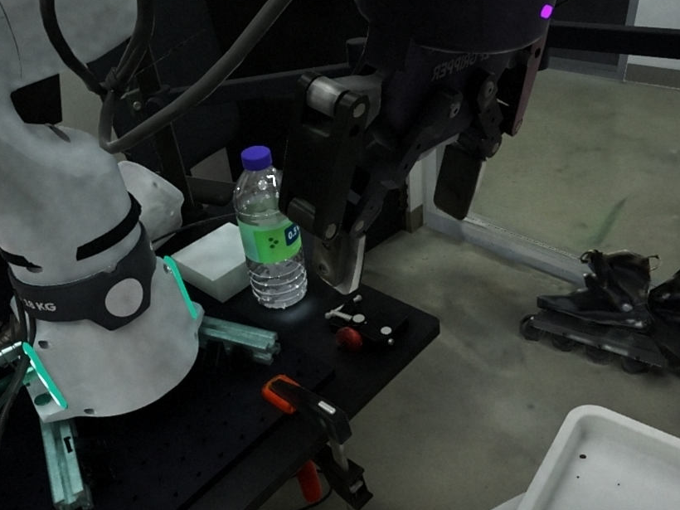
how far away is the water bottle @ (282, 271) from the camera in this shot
25.9 inches
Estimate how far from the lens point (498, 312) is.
73.7 inches
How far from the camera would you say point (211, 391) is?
23.2 inches
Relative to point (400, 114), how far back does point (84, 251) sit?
8.9 inches
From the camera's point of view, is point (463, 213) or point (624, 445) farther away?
point (624, 445)
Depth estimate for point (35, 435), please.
22.3 inches
